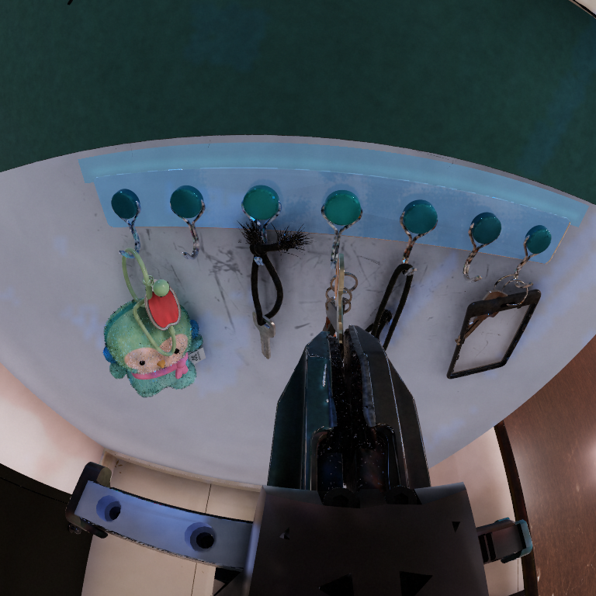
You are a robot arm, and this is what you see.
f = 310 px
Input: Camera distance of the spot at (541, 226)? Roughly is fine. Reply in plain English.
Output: Depth: 14 cm.
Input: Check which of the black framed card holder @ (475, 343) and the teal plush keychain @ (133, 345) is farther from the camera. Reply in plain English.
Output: The more distant is the black framed card holder.
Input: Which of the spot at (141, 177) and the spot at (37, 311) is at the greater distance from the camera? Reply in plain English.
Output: Looks like the spot at (37, 311).
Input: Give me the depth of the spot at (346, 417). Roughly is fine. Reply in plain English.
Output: Roughly 7 cm.
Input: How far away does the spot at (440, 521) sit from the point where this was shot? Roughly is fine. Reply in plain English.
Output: That's 3 cm.
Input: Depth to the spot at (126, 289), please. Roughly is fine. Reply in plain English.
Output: Approximately 23 cm.
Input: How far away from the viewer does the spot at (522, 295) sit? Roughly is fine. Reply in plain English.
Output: 18 cm.
